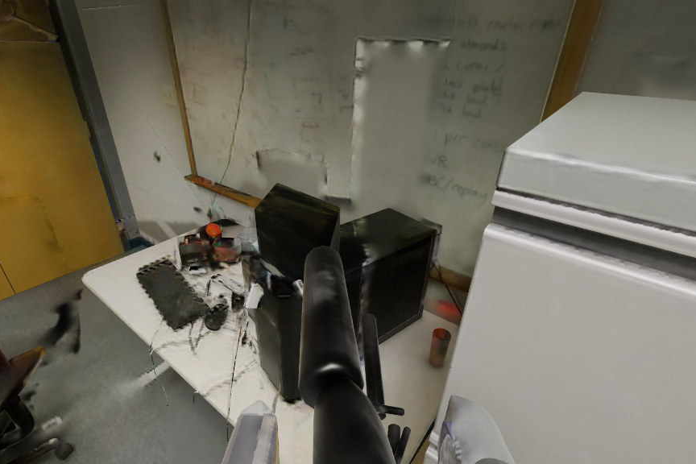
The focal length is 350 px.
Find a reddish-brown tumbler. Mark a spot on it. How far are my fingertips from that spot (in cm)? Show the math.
Where the fingertips would meet: pixel (355, 434), depth ≈ 8.1 cm
Reddish-brown tumbler: pixel (437, 358), depth ≈ 113.1 cm
Forward = object depth − fingertip depth = 113.1 − 8.1 = 105.0 cm
Right of the fingertips ≈ 33.1 cm
Down from the fingertips ≈ 36.2 cm
Total distance = √(forward² + right² + down²) = √(105.0² + 33.1² + 36.2²) = 115.9 cm
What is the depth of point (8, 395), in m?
1.153
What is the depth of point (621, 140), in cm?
27.7
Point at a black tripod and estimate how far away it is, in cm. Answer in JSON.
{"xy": [338, 394], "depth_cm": 8.0}
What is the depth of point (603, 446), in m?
0.286
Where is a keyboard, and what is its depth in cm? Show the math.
Pixel: (167, 281)
Edges: (156, 304), (188, 282)
Span in the image = √((188 − 156)² + (304 − 282)²) = 39 px
True span ≈ 15.6 cm
Distance from the camera = focal length × true span / span in the image = 350 × 15.6 / 39 = 140.0 cm
